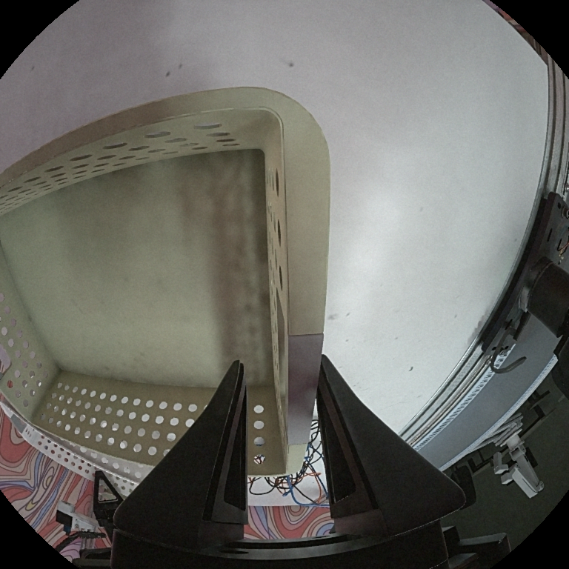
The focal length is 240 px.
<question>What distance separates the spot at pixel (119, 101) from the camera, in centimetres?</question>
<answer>9.1 cm</answer>
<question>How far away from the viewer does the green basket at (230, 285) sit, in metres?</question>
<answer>0.154 m</answer>
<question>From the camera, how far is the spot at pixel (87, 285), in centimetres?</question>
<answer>14.5 cm</answer>
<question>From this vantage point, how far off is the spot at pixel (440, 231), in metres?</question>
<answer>0.146 m</answer>
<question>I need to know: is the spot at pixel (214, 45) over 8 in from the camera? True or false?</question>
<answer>false</answer>
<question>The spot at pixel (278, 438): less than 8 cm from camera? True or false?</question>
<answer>false</answer>
